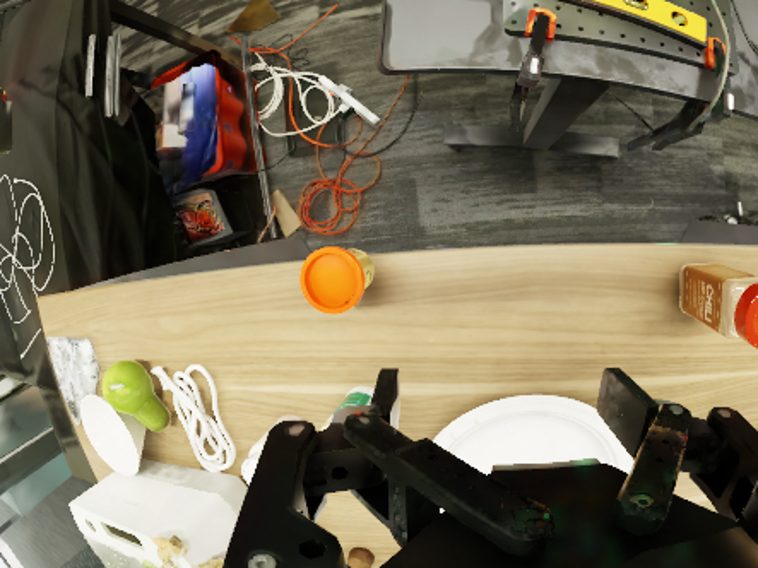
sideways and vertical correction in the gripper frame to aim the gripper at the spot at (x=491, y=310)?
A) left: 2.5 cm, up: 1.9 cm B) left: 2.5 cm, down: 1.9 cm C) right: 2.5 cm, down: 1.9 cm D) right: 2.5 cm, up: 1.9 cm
C
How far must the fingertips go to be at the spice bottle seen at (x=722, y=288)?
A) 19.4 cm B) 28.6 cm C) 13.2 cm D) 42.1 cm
A
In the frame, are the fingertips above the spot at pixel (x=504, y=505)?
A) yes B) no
A
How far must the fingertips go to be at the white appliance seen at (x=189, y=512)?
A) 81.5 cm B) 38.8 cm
B
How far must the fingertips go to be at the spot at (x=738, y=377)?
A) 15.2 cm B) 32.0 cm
B
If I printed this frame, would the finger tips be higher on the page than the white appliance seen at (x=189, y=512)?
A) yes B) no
A
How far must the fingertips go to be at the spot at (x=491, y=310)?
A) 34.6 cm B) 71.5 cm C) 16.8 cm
C
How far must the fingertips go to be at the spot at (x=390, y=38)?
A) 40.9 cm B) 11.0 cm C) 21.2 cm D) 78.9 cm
A
